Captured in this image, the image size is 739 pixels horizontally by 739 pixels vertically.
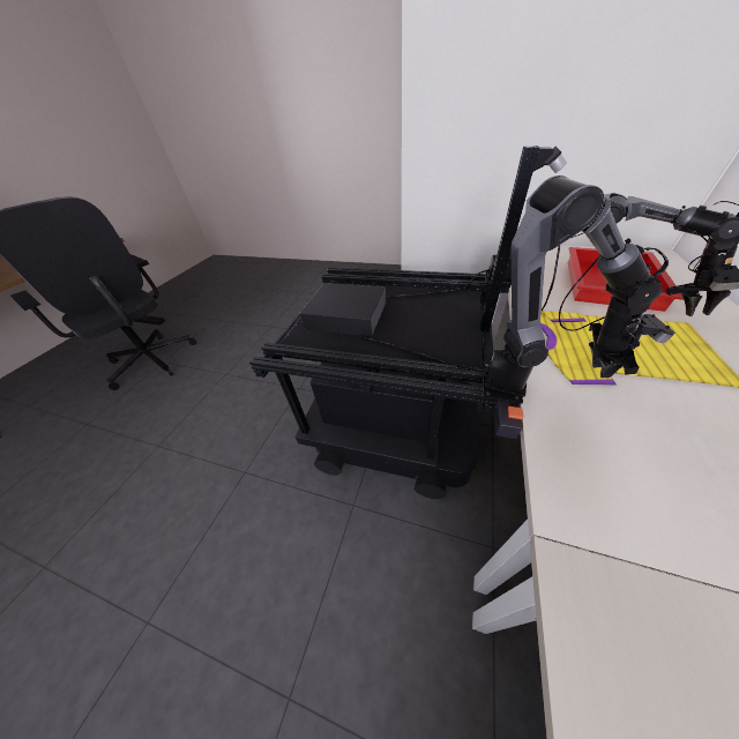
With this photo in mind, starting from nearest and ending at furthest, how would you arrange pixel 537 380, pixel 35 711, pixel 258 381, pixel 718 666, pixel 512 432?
pixel 718 666
pixel 512 432
pixel 537 380
pixel 35 711
pixel 258 381

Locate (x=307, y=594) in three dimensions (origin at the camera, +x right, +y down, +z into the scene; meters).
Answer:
(-0.235, 0.854, 1.046)

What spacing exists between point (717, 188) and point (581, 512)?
1461 millimetres

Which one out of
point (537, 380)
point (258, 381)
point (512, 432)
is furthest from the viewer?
point (258, 381)

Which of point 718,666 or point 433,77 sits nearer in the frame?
point 718,666

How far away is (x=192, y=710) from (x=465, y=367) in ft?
4.429

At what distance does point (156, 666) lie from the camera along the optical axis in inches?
36.84

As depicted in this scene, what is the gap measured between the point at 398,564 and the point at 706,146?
195.2 cm

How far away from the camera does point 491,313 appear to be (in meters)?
0.880

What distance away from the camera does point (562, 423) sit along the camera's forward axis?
2.115 feet

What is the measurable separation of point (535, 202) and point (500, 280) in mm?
357

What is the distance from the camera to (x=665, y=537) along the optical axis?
470 millimetres

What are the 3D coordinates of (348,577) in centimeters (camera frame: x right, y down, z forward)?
(-8.3, 81.3, 107.3)

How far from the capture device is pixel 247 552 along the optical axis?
1162 mm

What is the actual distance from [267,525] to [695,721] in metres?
1.268

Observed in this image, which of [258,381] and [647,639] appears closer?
[647,639]

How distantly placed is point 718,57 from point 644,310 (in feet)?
3.670

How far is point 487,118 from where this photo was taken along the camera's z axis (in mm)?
1145

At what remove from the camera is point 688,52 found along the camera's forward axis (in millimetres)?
896

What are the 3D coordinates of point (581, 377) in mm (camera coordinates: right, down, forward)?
(566, 20, 735)

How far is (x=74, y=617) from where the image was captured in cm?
104.9

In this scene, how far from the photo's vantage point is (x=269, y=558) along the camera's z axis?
1.141 metres

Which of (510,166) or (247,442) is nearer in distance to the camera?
(510,166)
